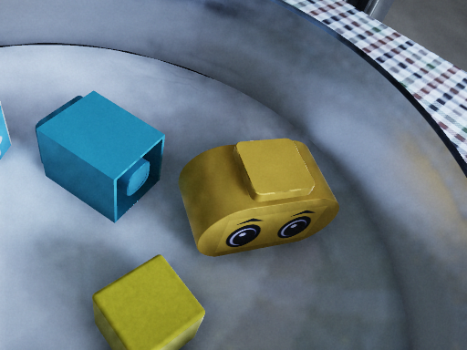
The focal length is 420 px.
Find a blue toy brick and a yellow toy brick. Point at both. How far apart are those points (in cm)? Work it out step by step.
Blue toy brick: at (82, 149), depth ≈ 16.2 cm
Yellow toy brick: at (238, 203), depth ≈ 15.7 cm
Difference in the image plane ≈ 6.4 cm
Depth difference = 16.2 - 15.7 = 0.5 cm
Straight-line distance = sqrt(difference in the image plane^2 + depth difference^2) = sqrt(6.4^2 + 0.5^2) = 6.4 cm
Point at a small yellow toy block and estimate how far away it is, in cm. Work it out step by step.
Pixel: (150, 288)
Opposite edges: (106, 341), (186, 287)
Size in the image = sqrt((186 - 106)^2 + (341 - 287)^2) = 97 px
Actual size ≈ 3.4 cm
Depth = focal length * actual size / size in the image = 420 * 3.4 / 97 = 14.7 cm
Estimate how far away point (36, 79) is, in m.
0.221
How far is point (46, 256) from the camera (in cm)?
16.3
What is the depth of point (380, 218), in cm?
20.8
